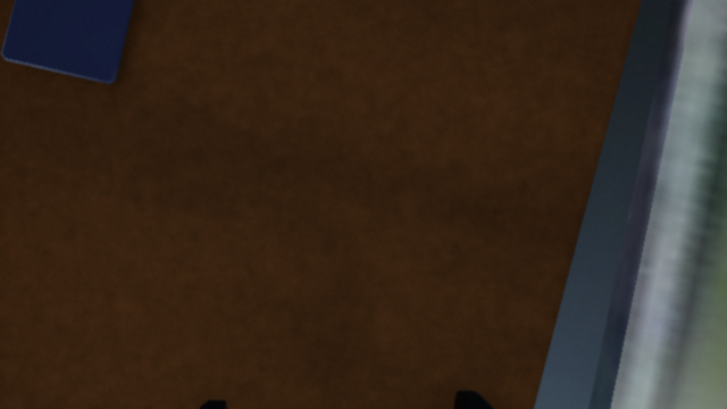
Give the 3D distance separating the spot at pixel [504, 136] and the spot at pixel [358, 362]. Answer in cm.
5.3 cm
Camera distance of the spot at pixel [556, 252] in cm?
14.5 cm
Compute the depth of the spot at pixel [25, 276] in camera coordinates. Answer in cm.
14.8 cm
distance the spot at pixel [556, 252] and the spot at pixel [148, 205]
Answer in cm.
8.1 cm
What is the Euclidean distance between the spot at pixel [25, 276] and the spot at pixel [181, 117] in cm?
4.4 cm
